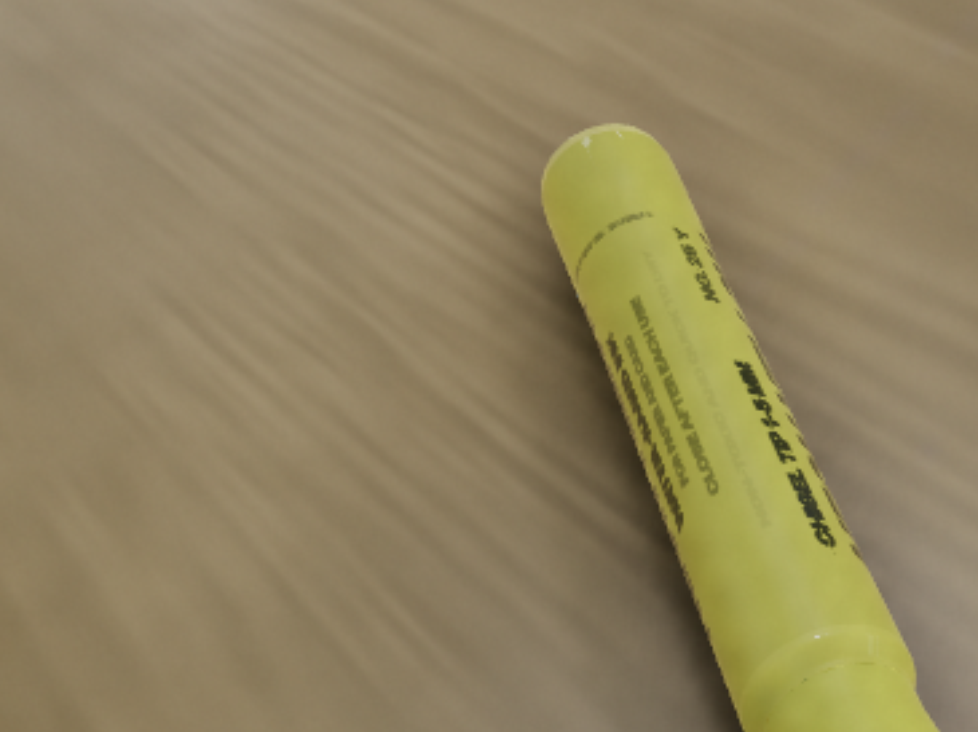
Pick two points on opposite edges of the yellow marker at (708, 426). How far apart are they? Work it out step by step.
Actual size: about 1.7 cm
Edges: (640, 457), (781, 394)
Size in pixels = sqrt((781 - 640)^2 + (457 - 394)^2) = 154 px
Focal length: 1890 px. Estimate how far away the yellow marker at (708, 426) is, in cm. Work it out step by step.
Distance from the camera = focal length * actual size / size in pixels = 1890 * 1.7 / 154 = 20.9 cm
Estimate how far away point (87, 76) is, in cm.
31.0
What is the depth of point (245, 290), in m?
0.255
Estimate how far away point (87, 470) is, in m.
0.230
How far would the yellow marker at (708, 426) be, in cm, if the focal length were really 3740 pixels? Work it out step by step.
Distance from the camera = focal length * actual size / size in pixels = 3740 * 1.7 / 154 = 41.3 cm
